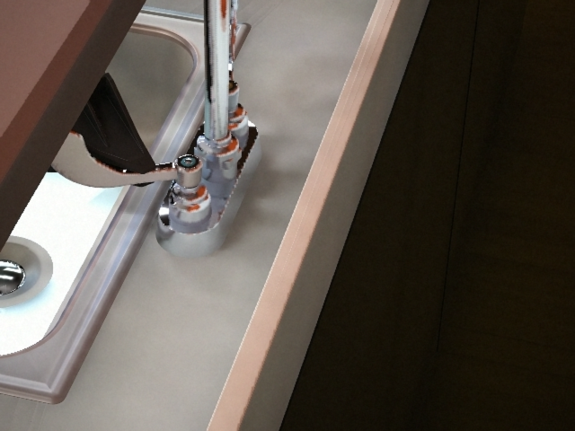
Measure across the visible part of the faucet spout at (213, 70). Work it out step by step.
Actual size ≈ 1.7 cm
Endpoints: (204, 70), (229, 70)
Size in pixels = 229 − 204 = 25 px
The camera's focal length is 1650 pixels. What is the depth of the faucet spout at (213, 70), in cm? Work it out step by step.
Distance = focal length × actual size ÷ size in pixels = 1650 × 1.7 ÷ 25 = 112.2 cm
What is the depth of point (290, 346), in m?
1.059
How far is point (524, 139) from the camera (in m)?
2.778
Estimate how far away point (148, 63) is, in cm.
145.3
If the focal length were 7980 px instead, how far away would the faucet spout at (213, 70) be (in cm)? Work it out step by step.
Distance = focal length × actual size ÷ size in pixels = 7980 × 1.7 ÷ 25 = 542.6 cm
